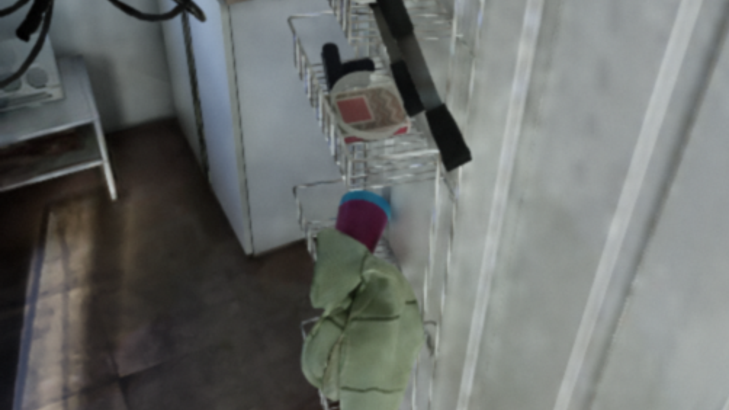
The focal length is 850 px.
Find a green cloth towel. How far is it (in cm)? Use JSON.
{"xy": [376, 355], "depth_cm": 104.5}
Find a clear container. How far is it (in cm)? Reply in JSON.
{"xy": [350, 82], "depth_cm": 101.9}
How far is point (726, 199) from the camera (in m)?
0.50
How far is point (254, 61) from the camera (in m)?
1.84
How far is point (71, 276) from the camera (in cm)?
210.2
